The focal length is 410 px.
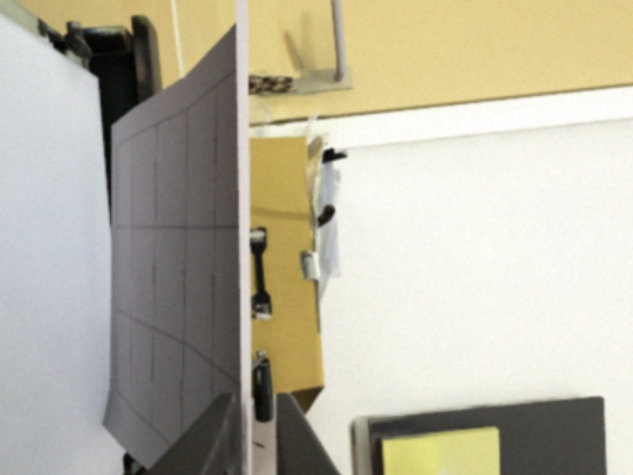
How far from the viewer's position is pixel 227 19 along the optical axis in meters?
0.778

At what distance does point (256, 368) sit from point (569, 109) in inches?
31.06

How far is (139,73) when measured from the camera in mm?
308

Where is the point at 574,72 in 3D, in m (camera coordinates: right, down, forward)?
(0.498, -0.322, 0.851)

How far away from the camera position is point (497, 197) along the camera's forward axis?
0.903 meters

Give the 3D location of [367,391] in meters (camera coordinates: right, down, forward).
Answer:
(0.109, 0.343, 0.911)

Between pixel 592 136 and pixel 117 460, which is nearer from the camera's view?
pixel 117 460

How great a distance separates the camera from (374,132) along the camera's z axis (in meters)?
0.832

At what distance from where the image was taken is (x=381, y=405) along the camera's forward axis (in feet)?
3.007

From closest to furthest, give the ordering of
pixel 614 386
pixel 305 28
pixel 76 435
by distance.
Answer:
pixel 76 435, pixel 305 28, pixel 614 386

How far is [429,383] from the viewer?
0.923 m

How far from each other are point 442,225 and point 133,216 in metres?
0.751

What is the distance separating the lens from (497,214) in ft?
2.973

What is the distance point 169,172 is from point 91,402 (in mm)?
185

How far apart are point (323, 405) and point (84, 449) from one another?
704 millimetres

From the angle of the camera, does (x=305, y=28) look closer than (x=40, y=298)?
No

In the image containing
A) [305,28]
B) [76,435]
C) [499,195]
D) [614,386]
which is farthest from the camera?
[614,386]

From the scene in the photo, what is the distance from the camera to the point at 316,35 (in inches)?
31.36

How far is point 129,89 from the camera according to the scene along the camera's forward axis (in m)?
0.318

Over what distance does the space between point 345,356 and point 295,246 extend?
380 millimetres

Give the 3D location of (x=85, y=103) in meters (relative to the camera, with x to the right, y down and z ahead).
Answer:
(-0.171, -0.099, 0.286)

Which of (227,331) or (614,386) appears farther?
(614,386)

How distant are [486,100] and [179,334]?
842mm
